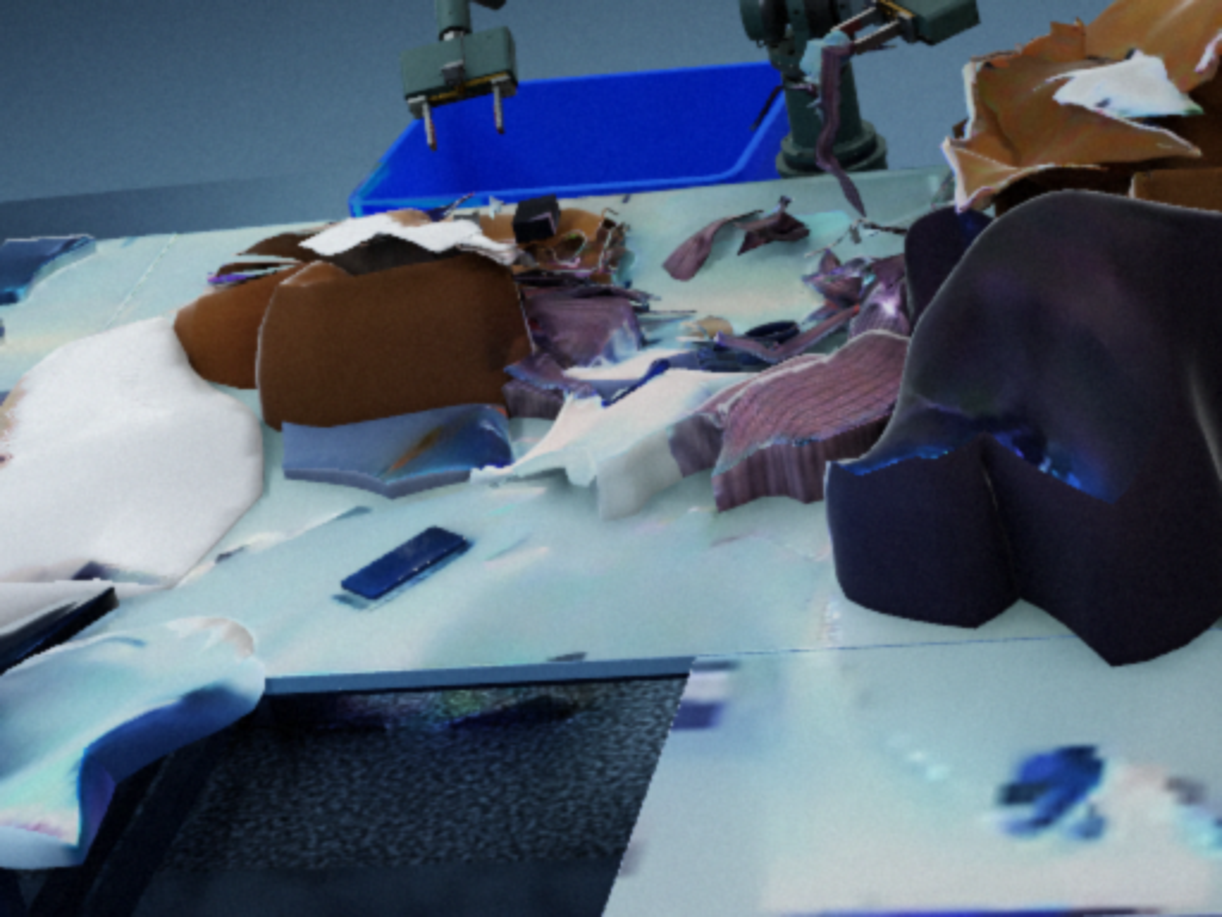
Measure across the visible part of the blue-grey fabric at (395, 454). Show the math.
True size ≈ 28.3 cm
Endpoints: (281, 467), (510, 442)
Apparent size = √((510 - 281)² + (467 - 442)²) = 230 px
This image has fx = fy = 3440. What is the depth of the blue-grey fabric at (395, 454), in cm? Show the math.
Distance = focal length · true size / apparent size = 3440 · 28.3 / 230 = 423.3 cm
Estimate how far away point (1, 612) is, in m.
3.932
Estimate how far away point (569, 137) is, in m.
6.145
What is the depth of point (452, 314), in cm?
413.4
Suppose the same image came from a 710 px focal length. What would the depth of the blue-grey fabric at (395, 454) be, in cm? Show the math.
Distance = focal length · true size / apparent size = 710 · 28.3 / 230 = 87.4 cm
